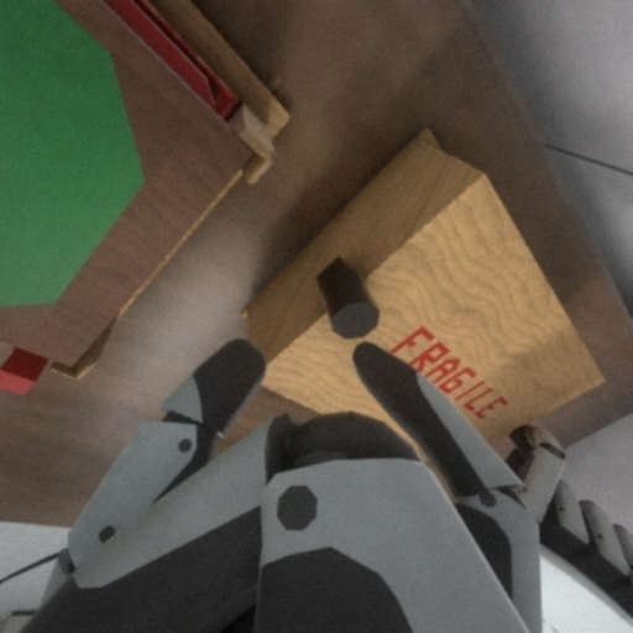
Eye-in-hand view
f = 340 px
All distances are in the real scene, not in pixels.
**Question:** Find the distance between pixel x=202, y=404 and pixel x=252, y=20. Use a full sentence.
**Answer:** The distance separating pixel x=202, y=404 and pixel x=252, y=20 is roughly 6.5 in.

**Question:** What distance separates pixel x=517, y=481 from pixel x=136, y=475? Use a full sentence.
**Answer:** The vector from pixel x=517, y=481 to pixel x=136, y=475 has a length of 3.5 in.

**Question:** How far does pixel x=287, y=10 lie from the point of view of this shot? Use a full sentence.
**Answer:** Pixel x=287, y=10 lies at roughly 5.9 in from the camera.

**Question:** quick q: pixel x=136, y=475 farther from cam than pixel x=209, y=142? (yes/no)
**Answer:** No.

